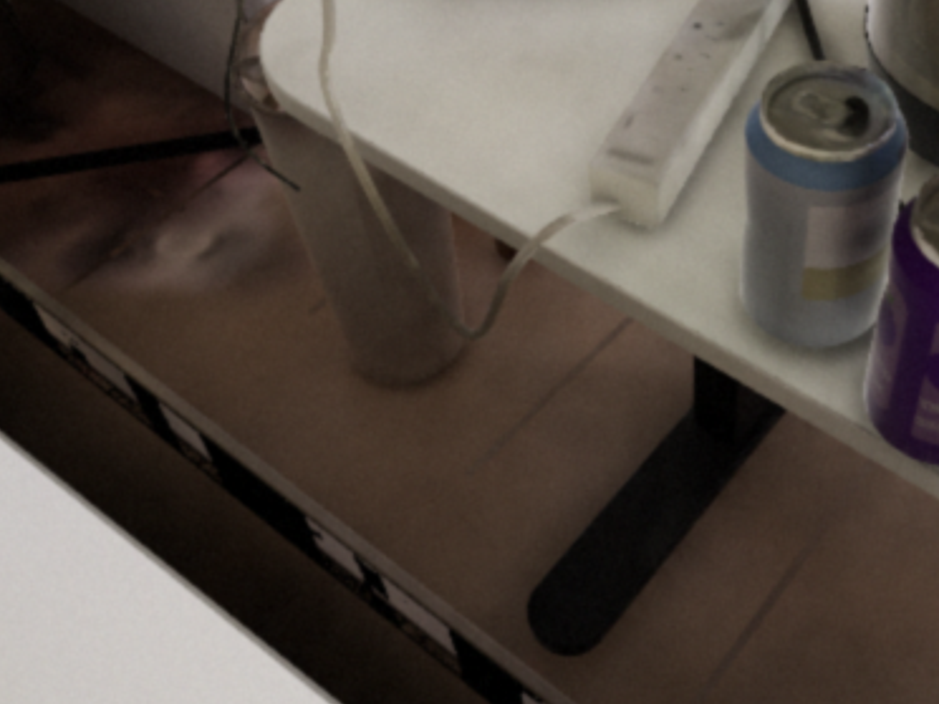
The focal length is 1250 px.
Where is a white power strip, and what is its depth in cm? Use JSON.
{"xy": [657, 132], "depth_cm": 61.9}
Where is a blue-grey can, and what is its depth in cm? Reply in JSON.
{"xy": [814, 278], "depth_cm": 52.3}
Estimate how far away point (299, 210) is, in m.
1.27
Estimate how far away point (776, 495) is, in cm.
135.8
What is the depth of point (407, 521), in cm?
135.2
